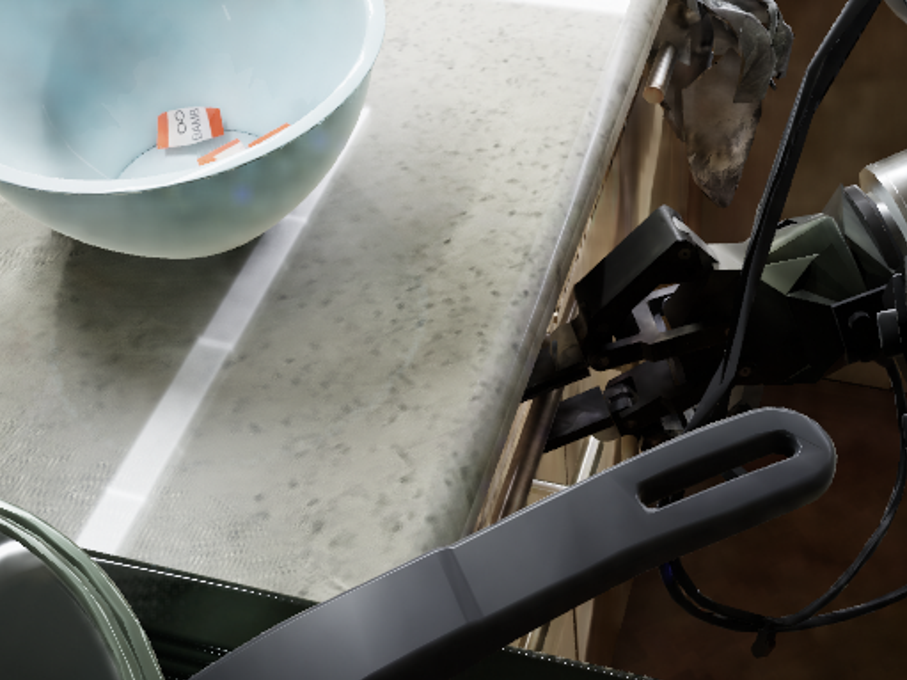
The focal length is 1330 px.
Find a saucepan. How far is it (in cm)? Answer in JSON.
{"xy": [355, 631], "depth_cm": 27.3}
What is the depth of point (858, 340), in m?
0.565
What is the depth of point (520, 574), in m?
0.274
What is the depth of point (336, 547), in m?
0.460
